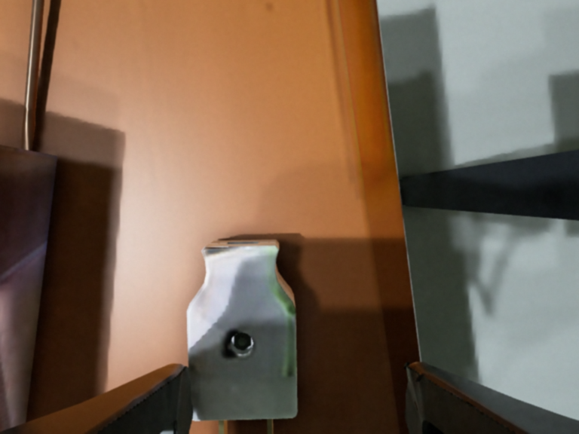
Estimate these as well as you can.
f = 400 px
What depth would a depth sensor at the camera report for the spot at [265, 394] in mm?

101 mm.

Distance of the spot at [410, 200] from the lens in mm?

582 mm.

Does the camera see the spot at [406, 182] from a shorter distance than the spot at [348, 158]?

No.

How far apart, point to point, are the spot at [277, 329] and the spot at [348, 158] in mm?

51 mm.

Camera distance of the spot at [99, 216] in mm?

114 mm.

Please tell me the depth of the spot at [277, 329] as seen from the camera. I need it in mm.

100 mm.

